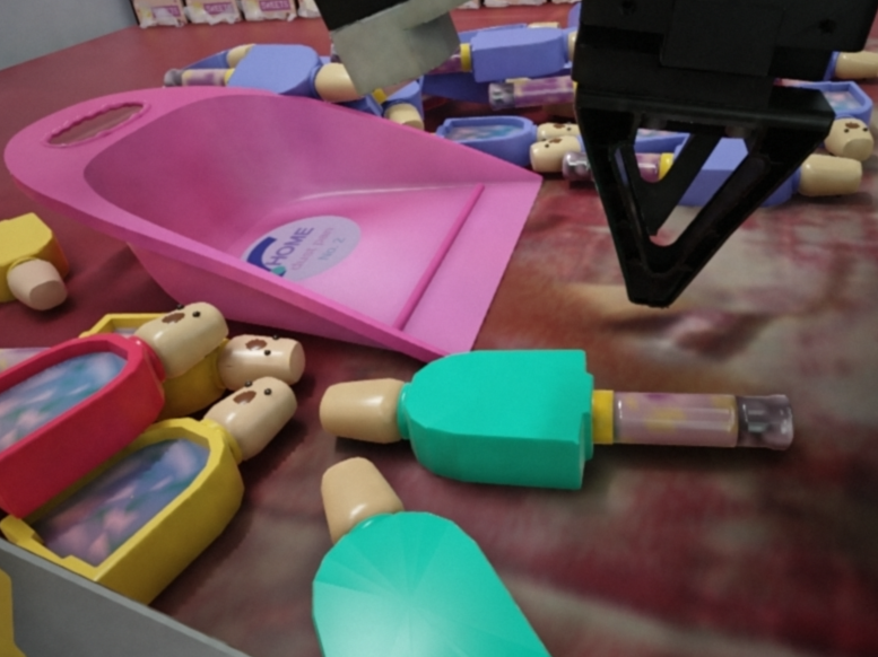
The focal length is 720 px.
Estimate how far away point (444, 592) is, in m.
0.217
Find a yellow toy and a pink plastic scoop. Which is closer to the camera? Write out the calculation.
Yellow toy: at (36, 266), depth ≈ 43.5 cm
Pink plastic scoop: at (333, 233), depth ≈ 48.7 cm
Depths: 43.5 < 48.7
Closer: yellow toy
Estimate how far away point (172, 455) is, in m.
0.288
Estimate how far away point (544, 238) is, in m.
0.455
